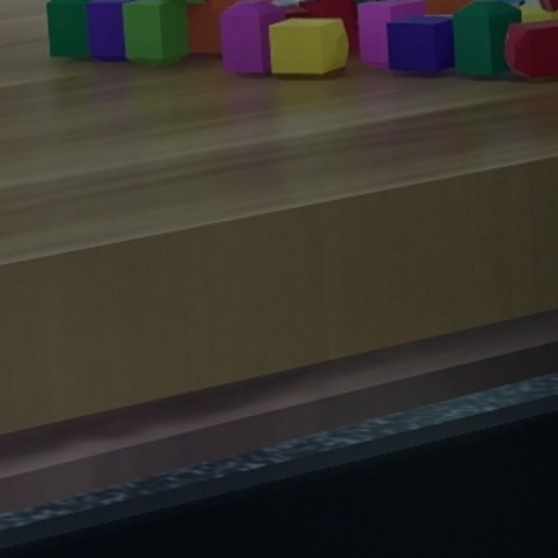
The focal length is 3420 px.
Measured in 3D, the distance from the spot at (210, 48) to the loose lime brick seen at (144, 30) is 1.3 cm.
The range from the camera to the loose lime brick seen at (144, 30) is 59.8 cm.
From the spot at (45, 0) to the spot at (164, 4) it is 10.9 cm.
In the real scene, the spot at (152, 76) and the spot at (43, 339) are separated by 15.3 cm, point to point.
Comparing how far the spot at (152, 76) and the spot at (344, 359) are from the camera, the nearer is the spot at (344, 359).
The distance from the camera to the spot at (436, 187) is 47.2 cm.
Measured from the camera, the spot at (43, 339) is 43.8 cm away.
